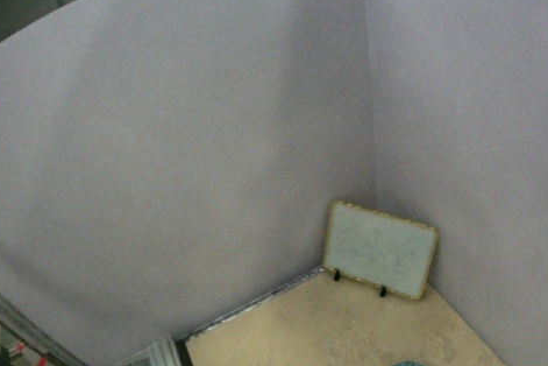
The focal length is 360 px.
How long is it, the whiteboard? 0.307 m.
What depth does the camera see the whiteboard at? 0.970 m.
